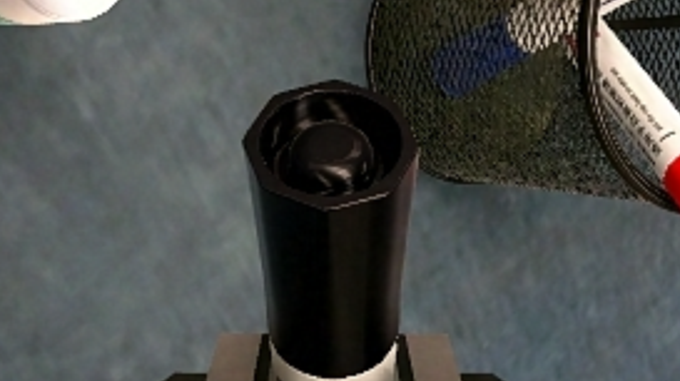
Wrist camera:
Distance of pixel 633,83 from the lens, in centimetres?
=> 35.4
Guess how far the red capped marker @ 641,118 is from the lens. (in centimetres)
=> 34.5
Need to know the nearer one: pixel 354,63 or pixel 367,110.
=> pixel 367,110
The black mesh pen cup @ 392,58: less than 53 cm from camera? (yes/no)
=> Yes
